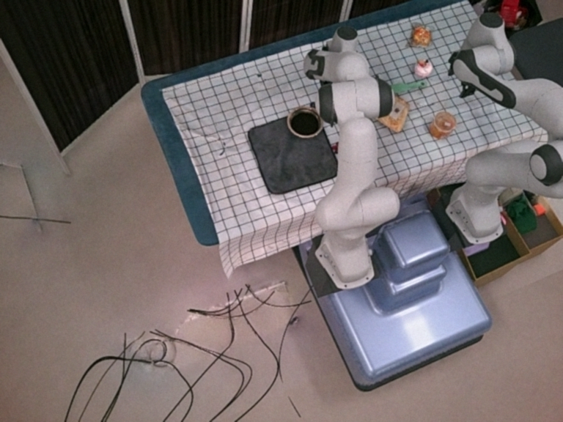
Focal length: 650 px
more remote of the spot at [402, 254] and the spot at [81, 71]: the spot at [81, 71]
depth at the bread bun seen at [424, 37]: 2.59 metres
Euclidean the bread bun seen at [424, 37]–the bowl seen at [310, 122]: 0.60 metres
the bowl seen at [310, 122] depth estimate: 2.44 metres
